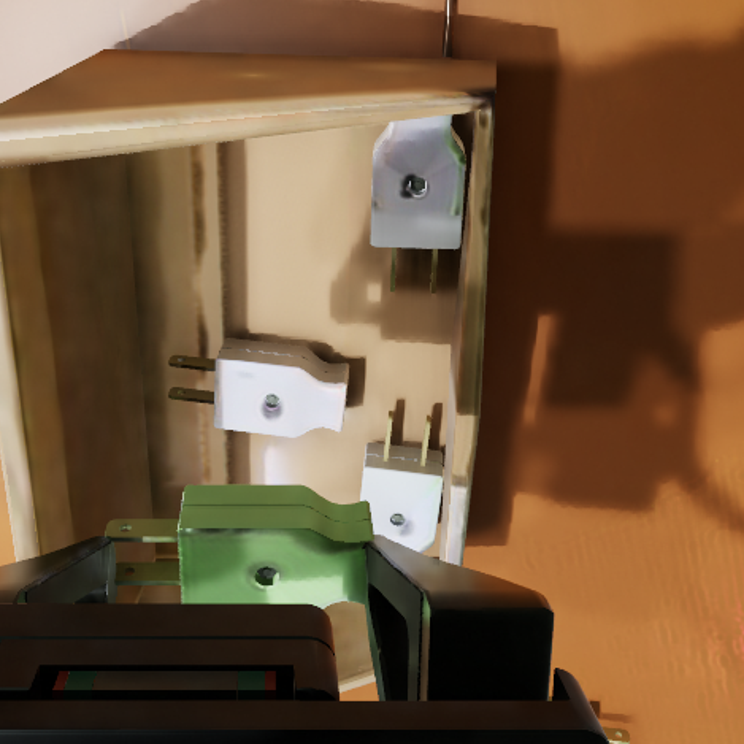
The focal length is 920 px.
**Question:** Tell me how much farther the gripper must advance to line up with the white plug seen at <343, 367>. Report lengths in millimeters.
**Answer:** 100 mm.

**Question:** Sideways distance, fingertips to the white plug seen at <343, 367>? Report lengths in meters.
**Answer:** 0.031 m right.

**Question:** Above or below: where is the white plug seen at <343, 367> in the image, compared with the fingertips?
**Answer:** Above.

